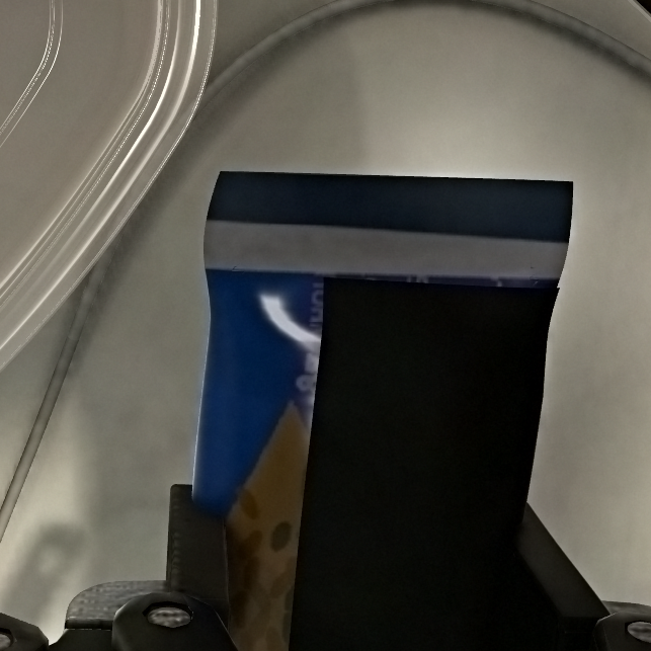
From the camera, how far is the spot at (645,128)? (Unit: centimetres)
27.7 cm
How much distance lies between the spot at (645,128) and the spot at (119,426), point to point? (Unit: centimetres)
14.4 cm
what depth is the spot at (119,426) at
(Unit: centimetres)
28.4 cm
